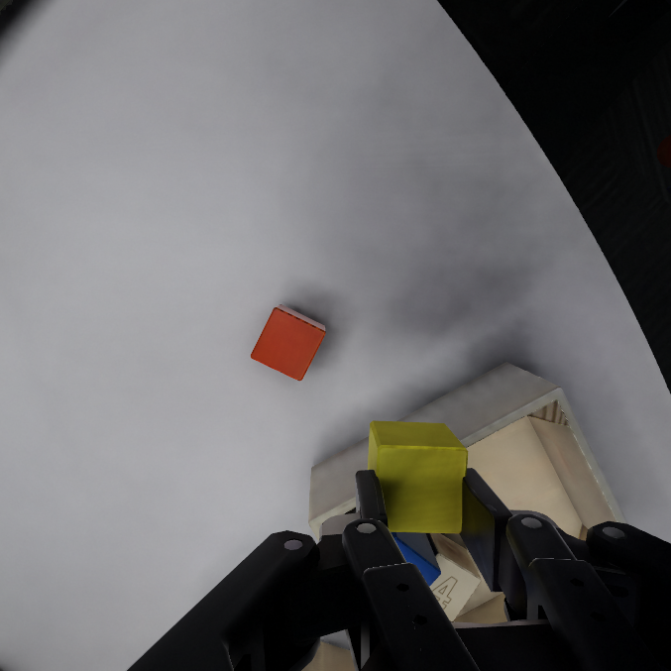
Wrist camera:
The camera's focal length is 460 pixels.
The distance of the yellow block located at 409,483 from the red block located at 282,352 is about ten centimetres.
The distance between the camera and the yellow block located at 409,483 comes out to fifteen centimetres.
Of the red block located at 282,352 and point 325,617, the camera is farther from the red block located at 282,352.
The distance between the lens and point 258,532 is twenty-eight centimetres.
